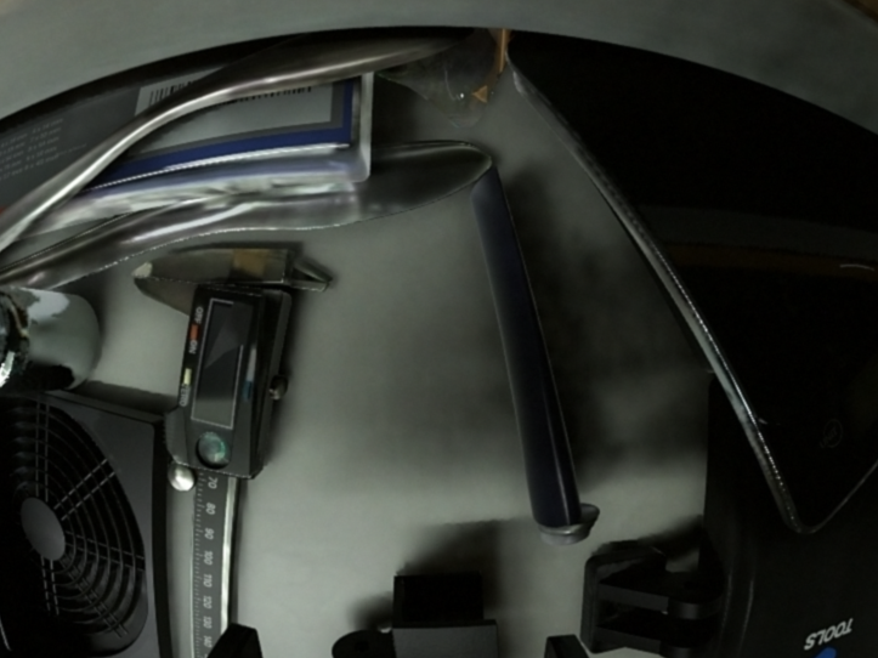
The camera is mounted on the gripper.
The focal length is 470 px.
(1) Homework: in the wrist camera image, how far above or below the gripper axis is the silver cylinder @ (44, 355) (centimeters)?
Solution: 7.6 centimeters up.
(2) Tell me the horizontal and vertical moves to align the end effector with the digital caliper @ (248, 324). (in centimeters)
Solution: 5.0 centimeters left, 8.4 centimeters up.
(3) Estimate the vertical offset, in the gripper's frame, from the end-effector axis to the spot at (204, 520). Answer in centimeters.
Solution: 1.6 centimeters up.
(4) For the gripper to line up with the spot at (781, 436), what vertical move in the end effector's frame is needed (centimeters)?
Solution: 5.0 centimeters up.
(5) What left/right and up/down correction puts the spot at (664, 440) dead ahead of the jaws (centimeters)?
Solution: 9.4 centimeters right, 4.3 centimeters up.
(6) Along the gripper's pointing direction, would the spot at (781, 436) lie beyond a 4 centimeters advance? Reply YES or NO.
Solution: NO.
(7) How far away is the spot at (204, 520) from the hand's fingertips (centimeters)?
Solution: 8.8 centimeters.
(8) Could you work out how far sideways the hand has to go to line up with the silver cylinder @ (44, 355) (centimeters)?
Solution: 12.2 centimeters left.
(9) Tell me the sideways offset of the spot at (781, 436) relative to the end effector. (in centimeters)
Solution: 11.9 centimeters right.
